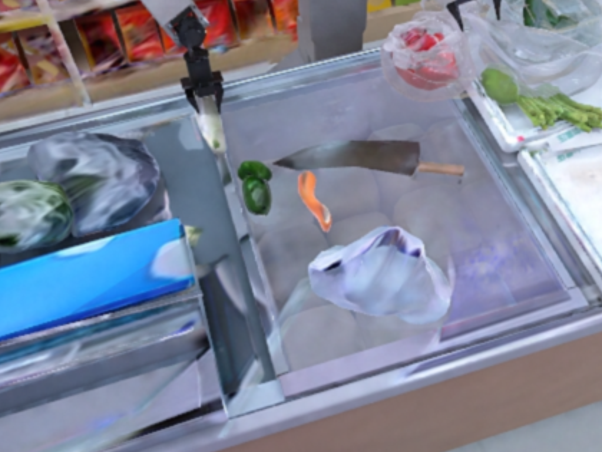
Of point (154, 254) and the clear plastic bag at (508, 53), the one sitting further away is the clear plastic bag at (508, 53).
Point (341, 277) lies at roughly 1.32 m from the camera.
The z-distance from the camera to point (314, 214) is 1.56 m.
